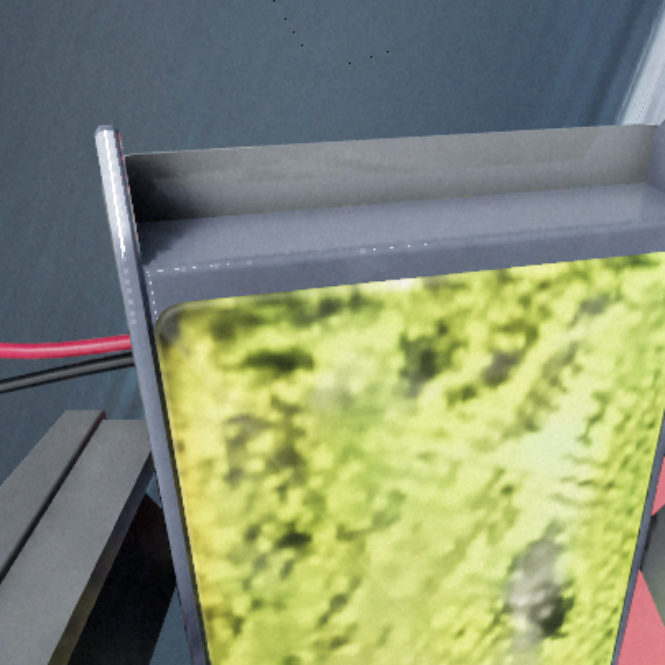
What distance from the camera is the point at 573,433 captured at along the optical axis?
0.071 metres

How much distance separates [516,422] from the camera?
0.069 m

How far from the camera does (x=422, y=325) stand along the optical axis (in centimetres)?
6.1

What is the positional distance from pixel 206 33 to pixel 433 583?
0.215 metres

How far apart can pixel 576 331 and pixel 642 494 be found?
0.025 meters

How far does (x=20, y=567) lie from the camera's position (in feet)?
0.214

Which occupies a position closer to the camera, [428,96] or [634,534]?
[634,534]

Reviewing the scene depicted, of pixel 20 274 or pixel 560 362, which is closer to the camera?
pixel 560 362

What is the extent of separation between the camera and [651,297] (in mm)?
65

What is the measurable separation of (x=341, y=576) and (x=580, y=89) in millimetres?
206

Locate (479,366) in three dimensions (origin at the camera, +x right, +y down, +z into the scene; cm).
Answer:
(1.4, 0.3, 6.5)

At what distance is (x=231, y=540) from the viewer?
69 millimetres

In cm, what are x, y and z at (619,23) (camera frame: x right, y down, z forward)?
(9.8, -10.6, 22.3)

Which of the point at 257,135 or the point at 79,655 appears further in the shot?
the point at 257,135

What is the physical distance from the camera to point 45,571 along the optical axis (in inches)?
2.54

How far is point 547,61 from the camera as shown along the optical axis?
0.227 meters

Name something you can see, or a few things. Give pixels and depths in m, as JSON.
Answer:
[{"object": "yellow battery pack", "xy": [341, 534], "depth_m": 0.071}]

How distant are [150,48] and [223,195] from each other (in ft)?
0.662
